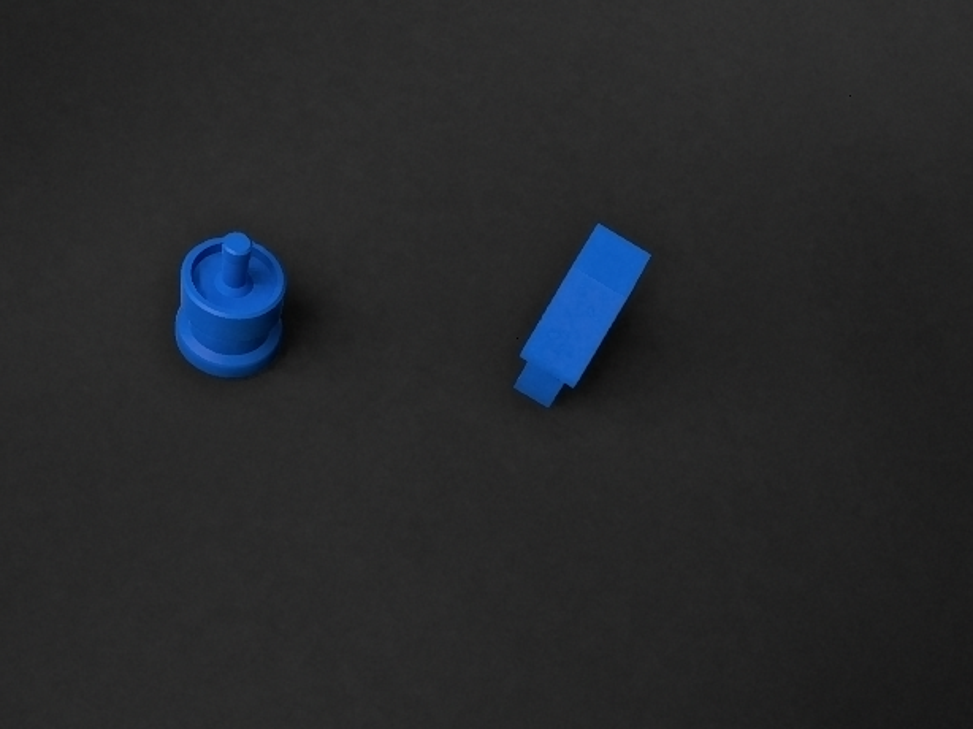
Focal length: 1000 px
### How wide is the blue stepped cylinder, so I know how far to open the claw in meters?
0.013 m

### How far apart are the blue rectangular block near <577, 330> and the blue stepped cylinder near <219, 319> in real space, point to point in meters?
0.048 m

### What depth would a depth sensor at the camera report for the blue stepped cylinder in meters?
0.129 m

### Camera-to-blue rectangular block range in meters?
0.143 m

